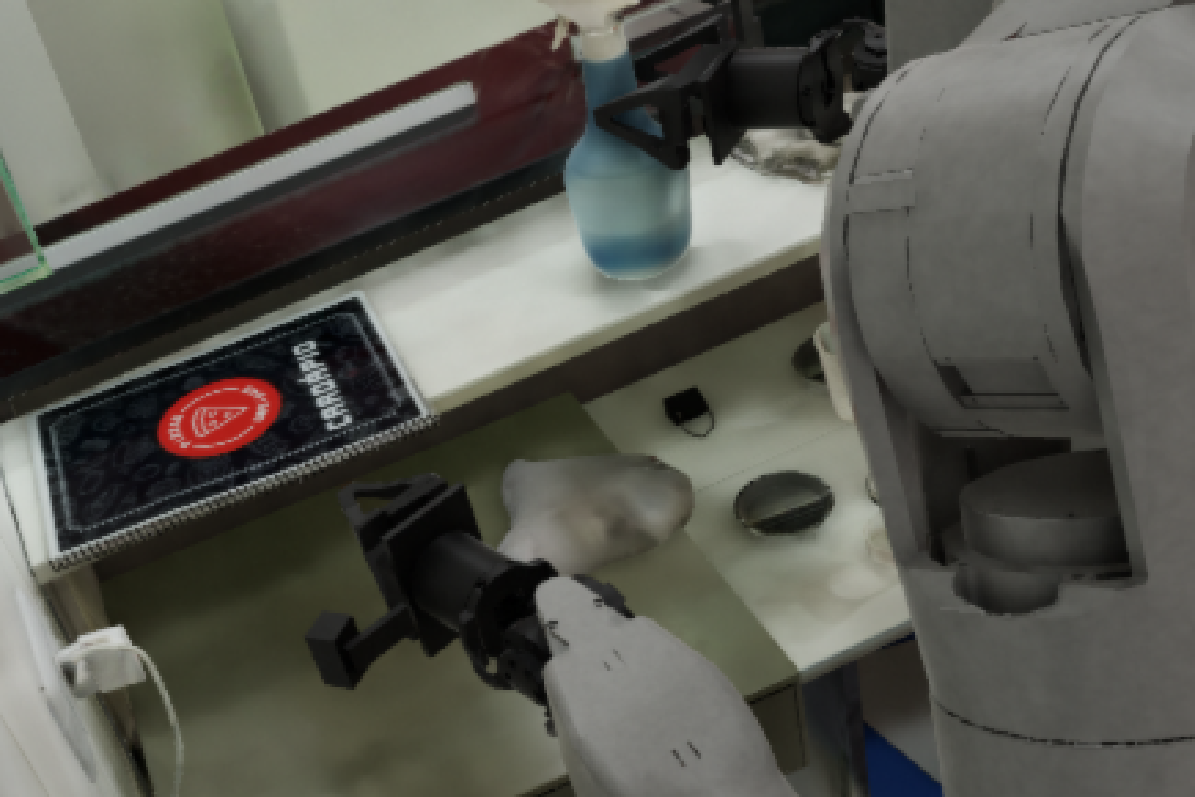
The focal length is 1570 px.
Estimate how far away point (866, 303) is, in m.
0.460
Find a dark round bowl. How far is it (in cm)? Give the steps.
Pixel: (795, 504)
Endpoints: (734, 504), (834, 504)
Apparent span = 834 - 734 = 100 px
True span: about 8.8 cm
Depth = focal length * true span / apparent span = 1570 * 8.8 / 100 = 138.2 cm
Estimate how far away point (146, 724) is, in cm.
126.1
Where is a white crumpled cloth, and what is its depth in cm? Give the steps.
Pixel: (608, 504)
Endpoints: (511, 519), (691, 509)
Apparent span = sqrt((691 - 511)^2 + (519 - 509)^2) = 180 px
True span: about 14.9 cm
Depth = focal length * true span / apparent span = 1570 * 14.9 / 180 = 130.0 cm
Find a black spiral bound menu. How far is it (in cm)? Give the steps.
Pixel: (317, 388)
Endpoints: (36, 496), (406, 357)
Apparent span = sqrt((406 - 36)^2 + (496 - 357)^2) = 395 px
True span: about 31.3 cm
Depth = focal length * true span / apparent span = 1570 * 31.3 / 395 = 124.4 cm
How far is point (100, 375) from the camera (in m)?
1.424
